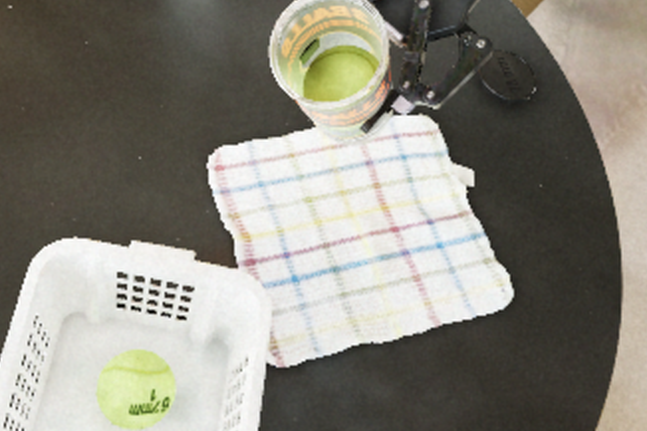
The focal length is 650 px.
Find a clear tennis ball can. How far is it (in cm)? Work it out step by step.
Pixel: (340, 8)
Endpoints: (272, 66), (390, 66)
Span in pixels = 390 - 272 = 118 px
Real span ~ 7.5 cm
Depth = focal length * real span / span in pixels = 650 * 7.5 / 118 = 41.3 cm
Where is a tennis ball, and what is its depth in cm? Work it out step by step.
Pixel: (129, 384)
Endpoints: (135, 350), (135, 430)
Span in pixels = 430 - 350 = 80 px
Real span ~ 6.5 cm
Depth = focal length * real span / span in pixels = 650 * 6.5 / 80 = 52.8 cm
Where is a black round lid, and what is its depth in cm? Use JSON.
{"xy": [511, 74], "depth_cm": 82.8}
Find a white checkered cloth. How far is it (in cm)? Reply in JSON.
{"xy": [376, 281], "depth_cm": 66.9}
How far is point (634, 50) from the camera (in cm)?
202.9
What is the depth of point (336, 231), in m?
0.689
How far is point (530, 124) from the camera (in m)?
0.808
